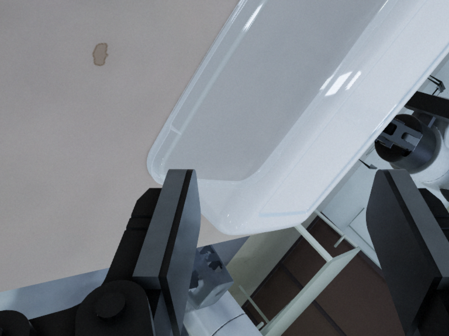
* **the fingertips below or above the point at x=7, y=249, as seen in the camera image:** above
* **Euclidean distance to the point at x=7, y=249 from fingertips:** 28.7cm
